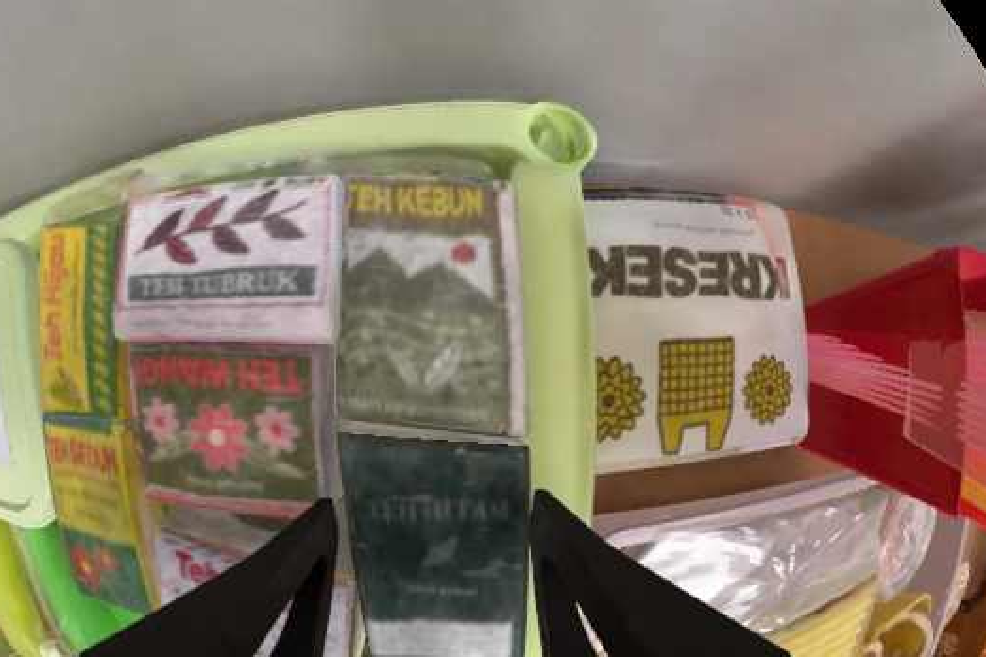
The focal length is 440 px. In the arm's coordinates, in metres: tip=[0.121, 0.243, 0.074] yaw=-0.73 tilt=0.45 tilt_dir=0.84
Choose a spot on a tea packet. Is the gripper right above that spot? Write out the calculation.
Tea packet: at (420, 361)
Going straight down, the gripper lands at: (432, 507)
Offset right in the image ≈ -0.004 m
Offset up in the image ≈ 0.038 m
Image right, in the arm's axes = (cos(yaw), sin(yaw)) = (cos(-0.73), sin(-0.73)) = (0.745, -0.667)
Image up, in the arm's axes = (-sin(yaw), cos(yaw)) = (0.667, 0.745)
Move = offset right × image right + offset up × image up = -0.004 × (0.745, -0.667) + 0.038 × (0.667, 0.745) = (0.022, 0.031) m
Goal = tip + move = (0.121, 0.243) + (0.022, 0.031) = (0.143, 0.274) m
Length of the move = √(0.022² + 0.031²) = 0.038 m
Lined up (within 0.02 m)? 0.038 ≥ 0.02, so no
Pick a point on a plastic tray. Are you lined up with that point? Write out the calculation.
Plastic tray: at (807, 489)
Going straight down, the gripper lands at: (432, 507)
Offset right in the image ≈ 0.174 m
Offset up in the image ≈ -0.017 m (measured parallel to the ground, though from here the point appears above the landing spot)
Image right, in the arm's axes = (cos(yaw), sin(yaw)) = (cos(-0.73), sin(-0.73)) = (0.745, -0.667)
Image up, in the arm's axes = (-sin(yaw), cos(yaw)) = (0.667, 0.745)
Move = offset right × image right + offset up × image up = 0.174 × (0.745, -0.667) + (-0.017) × (0.667, 0.745) = (0.118, -0.129) m
Goal = tip + move = (0.121, 0.243) + (0.118, -0.129) = (0.239, 0.114) m
Length of the move = √(0.118² + (-0.129)²) = 0.175 m
Lined up (within 0.02 m)? 0.175 ≥ 0.02, so no
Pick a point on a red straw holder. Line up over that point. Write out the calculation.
Red straw holder: at (917, 303)
Going straight down, the gripper lands at: (432, 507)
Offset right in the image ≈ 0.195 m
Offset up in the image ≈ 0.067 m
Image right, in the arm's axes = (cos(yaw), sin(yaw)) = (cos(-0.73), sin(-0.73)) = (0.745, -0.667)
Image up, in the arm's axes = (-sin(yaw), cos(yaw)) = (0.667, 0.745)
Move = offset right × image right + offset up × image up = 0.195 × (0.745, -0.667) + 0.067 × (0.667, 0.745) = (0.190, -0.080) m
Goal = tip + move = (0.121, 0.243) + (0.190, -0.080) = (0.311, 0.163) m
Length of the move = √(0.190² + (-0.080)²) = 0.206 m
Lined up to begin with (within 0.02 m)? 0.206 ≥ 0.02, so no
